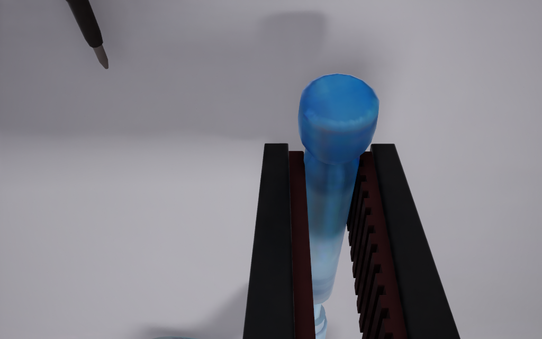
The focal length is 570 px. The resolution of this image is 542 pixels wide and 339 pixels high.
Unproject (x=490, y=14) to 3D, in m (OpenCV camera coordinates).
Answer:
(0.044, -0.031, 0.114)

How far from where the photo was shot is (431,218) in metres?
0.17

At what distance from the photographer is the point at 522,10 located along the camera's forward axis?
113 millimetres

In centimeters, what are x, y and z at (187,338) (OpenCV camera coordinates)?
(-3.6, 7.4, 24.9)

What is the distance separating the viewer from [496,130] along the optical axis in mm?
142

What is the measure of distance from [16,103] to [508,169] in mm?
127

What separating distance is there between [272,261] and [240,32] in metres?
0.05

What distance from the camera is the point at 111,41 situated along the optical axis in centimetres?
11.9

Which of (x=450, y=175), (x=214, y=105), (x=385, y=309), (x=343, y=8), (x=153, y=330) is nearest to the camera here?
(x=385, y=309)

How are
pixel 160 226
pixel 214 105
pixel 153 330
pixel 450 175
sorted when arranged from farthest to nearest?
pixel 153 330, pixel 160 226, pixel 450 175, pixel 214 105

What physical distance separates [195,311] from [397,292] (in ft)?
0.51

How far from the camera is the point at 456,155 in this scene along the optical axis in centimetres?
15.0

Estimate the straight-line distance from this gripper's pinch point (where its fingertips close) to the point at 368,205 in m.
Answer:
0.02

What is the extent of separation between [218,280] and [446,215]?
8.5cm

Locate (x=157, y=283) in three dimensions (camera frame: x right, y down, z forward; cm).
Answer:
(-4.2, 4.2, 20.9)

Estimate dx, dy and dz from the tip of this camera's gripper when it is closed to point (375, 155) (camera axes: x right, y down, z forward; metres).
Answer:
(0.008, -0.008, -0.008)

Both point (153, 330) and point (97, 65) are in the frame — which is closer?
point (97, 65)

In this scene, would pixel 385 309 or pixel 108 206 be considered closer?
pixel 385 309

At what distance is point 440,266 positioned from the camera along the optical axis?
7.88 inches

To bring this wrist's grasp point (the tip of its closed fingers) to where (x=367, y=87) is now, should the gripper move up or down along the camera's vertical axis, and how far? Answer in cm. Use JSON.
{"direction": "up", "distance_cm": 1.9}

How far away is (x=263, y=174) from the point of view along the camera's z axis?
10.5 centimetres

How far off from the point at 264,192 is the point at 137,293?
132 millimetres

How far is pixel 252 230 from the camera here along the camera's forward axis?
0.18 meters

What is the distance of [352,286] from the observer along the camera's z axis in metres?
0.21

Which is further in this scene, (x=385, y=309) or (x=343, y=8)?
(x=343, y=8)

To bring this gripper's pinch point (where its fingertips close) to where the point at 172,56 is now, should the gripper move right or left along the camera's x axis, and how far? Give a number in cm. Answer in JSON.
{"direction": "left", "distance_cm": 3.3}

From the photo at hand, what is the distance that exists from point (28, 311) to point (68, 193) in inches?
3.63
